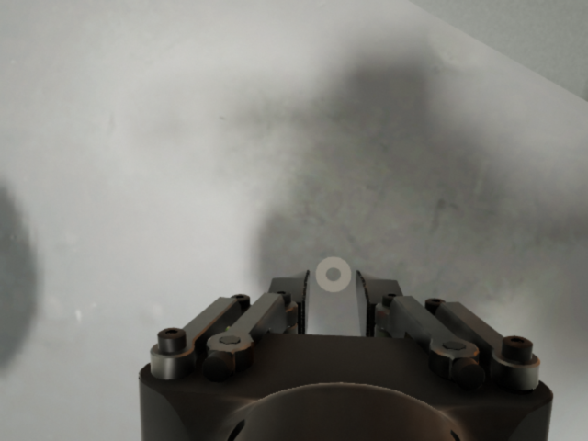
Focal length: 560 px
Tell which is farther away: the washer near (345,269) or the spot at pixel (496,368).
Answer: The washer near (345,269).
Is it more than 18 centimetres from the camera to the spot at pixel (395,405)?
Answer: No.
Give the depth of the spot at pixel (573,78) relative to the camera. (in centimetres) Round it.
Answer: 69 centimetres.
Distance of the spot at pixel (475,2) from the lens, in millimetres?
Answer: 679 millimetres.
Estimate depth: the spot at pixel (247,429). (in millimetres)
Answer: 96 millimetres.
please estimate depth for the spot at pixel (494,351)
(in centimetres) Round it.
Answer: 12 centimetres.
